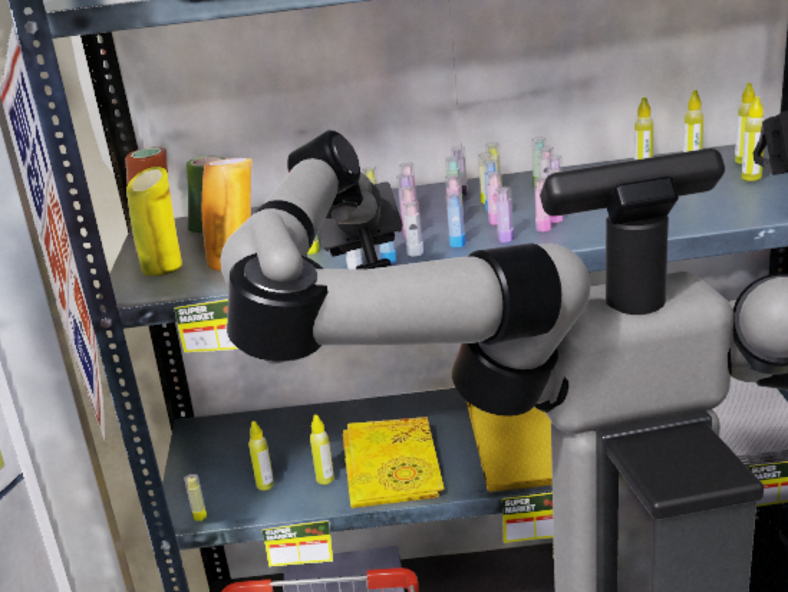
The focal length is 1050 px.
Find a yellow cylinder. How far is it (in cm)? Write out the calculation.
Pixel: (152, 211)
Edges: (144, 169), (161, 275)
Size in the image = √((161 - 144)² + (275 - 169)²) = 107 px
Actual size ≈ 15.2 cm
Distance from the camera = focal length × actual size / size in the image = 1050 × 15.2 / 107 = 149.2 cm
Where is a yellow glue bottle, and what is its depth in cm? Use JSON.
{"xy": [317, 447], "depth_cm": 168.5}
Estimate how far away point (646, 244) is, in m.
1.023
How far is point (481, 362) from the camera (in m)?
1.030
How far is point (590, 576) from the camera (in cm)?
118.8
